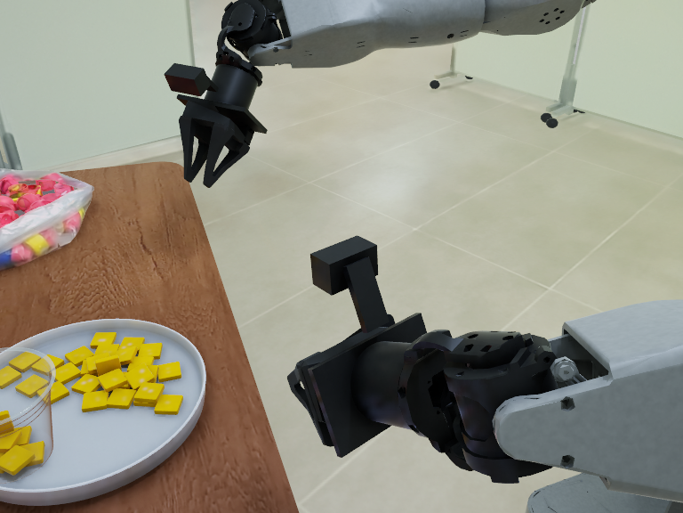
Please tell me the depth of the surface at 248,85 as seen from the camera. About 829 mm.
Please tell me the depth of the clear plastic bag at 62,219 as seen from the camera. About 925 mm.
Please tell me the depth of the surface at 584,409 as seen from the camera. About 304 mm.
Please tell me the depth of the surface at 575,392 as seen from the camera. About 304 mm.
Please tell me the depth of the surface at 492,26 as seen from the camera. About 900 mm.
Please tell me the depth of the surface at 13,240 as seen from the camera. About 869 mm.
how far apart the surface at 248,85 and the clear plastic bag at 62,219 About 337 mm.
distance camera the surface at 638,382 About 300 mm.
